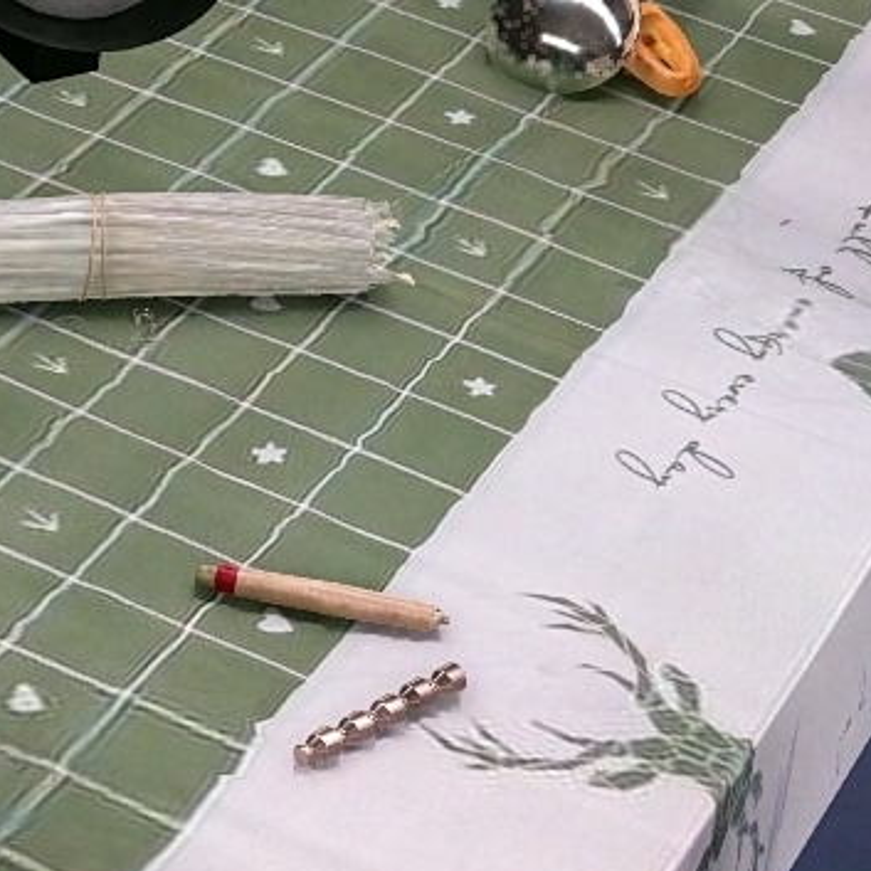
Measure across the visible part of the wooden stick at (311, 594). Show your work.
Real size ≈ 9.6 cm
Opposite edges: (195, 571), (448, 622)
Size in pixels = √((448 − 195)² + (622 − 571)²) = 258 px
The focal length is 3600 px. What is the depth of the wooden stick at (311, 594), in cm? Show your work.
Distance from the camera = focal length × real size / size in pixels = 3600 × 9.6 / 258 = 134.0 cm
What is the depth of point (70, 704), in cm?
128.3
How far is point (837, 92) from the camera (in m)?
1.732
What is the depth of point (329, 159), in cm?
160.8
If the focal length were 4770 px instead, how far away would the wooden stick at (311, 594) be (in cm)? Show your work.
Distance from the camera = focal length × real size / size in pixels = 4770 × 9.6 / 258 = 177.5 cm
